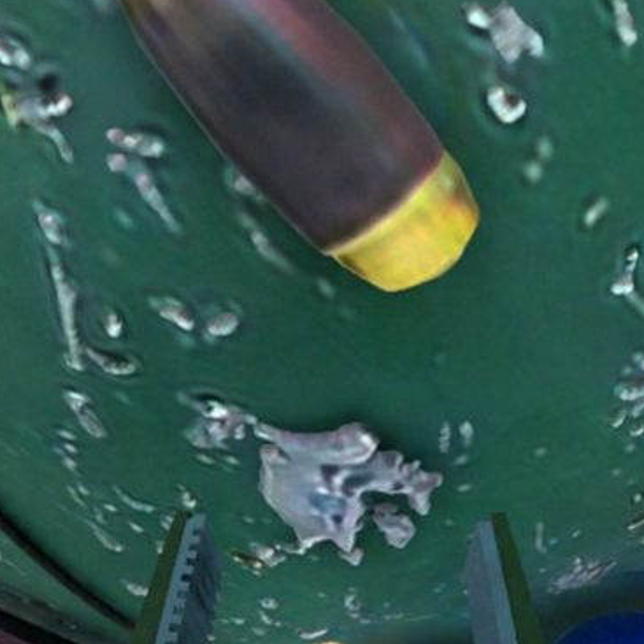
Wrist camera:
Is pixel (x=151, y=639) in front of pixel (x=327, y=493), as seen from the camera?
Answer:
Yes
From where the camera is, is pixel (x=228, y=67) the more distant one compared to pixel (x=578, y=634)?
Answer:
No
Check whether the distance from the camera to pixel (x=244, y=21) exceeds 1 inch.
Answer:
Yes
Along the viewing direction, how far away is pixel (x=299, y=209)?
Answer:
About 2.8 inches
Distance of pixel (x=497, y=523) from the lens?
Answer:
About 4.1 inches
What is the direct line distance between pixel (x=151, y=639) and pixel (x=299, y=209)?
Answer:
About 3.3 inches
Q: distance between pixel (x=244, y=21) and pixel (x=578, y=634)?
Answer:
About 9.5 inches
